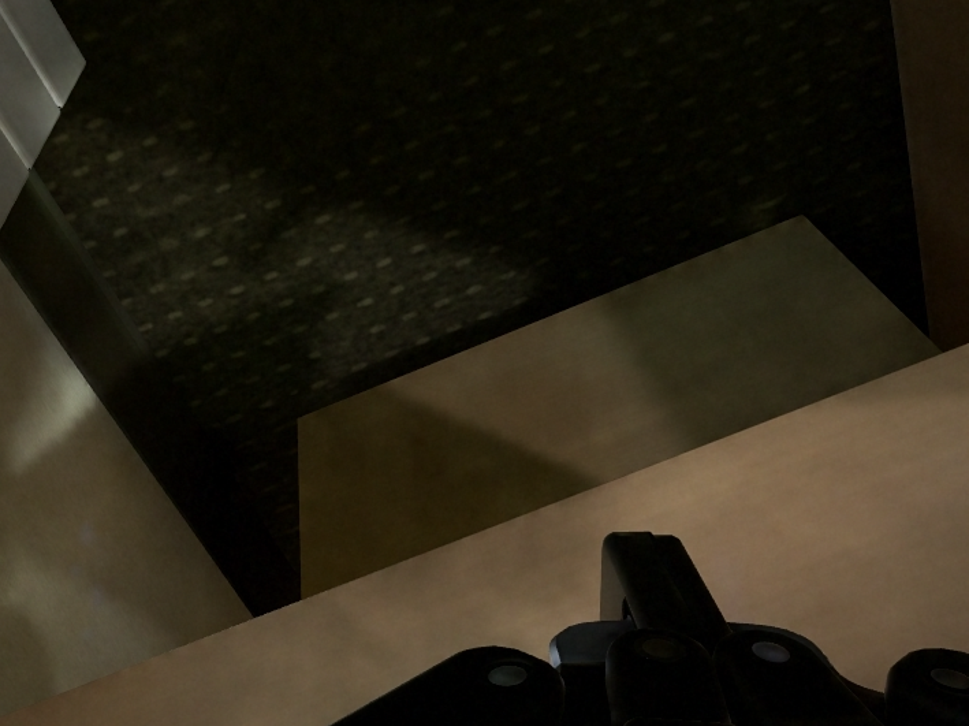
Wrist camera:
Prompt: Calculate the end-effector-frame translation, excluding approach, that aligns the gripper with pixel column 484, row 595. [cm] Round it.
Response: Left by 2 cm, down by 4 cm.

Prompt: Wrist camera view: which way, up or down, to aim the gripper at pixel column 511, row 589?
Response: Down.

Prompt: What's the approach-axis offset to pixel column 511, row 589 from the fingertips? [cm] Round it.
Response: Approximately 8 cm.

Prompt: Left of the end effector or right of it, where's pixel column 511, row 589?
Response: Left.

